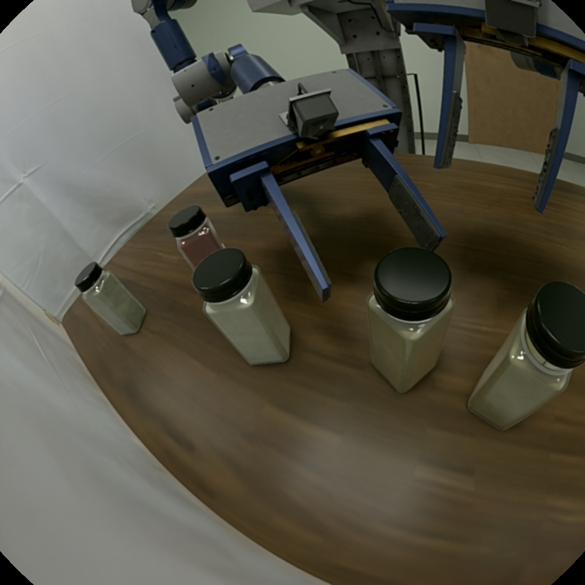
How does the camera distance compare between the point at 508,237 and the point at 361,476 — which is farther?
the point at 508,237

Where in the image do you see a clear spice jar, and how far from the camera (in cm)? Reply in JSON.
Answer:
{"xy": [257, 331], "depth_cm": 19.0}

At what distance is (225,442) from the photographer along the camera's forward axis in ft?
0.63

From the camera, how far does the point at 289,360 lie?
22.7 cm

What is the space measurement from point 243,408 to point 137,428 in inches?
4.83

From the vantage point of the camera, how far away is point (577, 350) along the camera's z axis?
0.06 meters

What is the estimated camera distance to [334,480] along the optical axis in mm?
152

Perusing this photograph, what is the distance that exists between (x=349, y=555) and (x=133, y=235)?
669mm

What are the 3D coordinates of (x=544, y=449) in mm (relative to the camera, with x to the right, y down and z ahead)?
(180, 112, 107)

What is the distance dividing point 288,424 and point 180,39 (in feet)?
2.23

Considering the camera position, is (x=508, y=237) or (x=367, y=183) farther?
(x=367, y=183)

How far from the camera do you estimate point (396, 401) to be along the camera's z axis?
177 millimetres

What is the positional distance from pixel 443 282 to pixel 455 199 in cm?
27.5

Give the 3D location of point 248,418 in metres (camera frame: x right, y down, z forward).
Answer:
(-0.036, 0.103, 0.201)

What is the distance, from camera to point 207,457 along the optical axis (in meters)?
0.18

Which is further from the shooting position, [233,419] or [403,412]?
[233,419]

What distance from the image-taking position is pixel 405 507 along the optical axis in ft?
0.41

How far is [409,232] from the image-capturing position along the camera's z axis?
0.29 m
